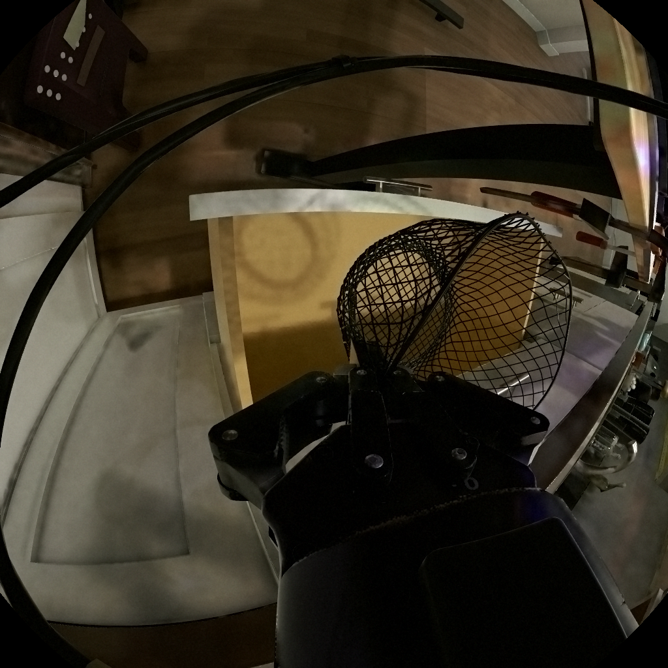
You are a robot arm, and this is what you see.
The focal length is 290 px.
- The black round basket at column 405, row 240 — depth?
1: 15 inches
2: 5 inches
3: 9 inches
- 3
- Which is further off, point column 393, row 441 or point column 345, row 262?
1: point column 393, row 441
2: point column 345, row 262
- 2
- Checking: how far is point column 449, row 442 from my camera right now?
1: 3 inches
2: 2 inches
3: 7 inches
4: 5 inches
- 1
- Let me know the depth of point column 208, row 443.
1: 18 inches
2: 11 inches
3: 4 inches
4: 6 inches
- 2
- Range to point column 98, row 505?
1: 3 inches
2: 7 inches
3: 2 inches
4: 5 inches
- 2
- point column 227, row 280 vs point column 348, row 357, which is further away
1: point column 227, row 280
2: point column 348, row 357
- 1
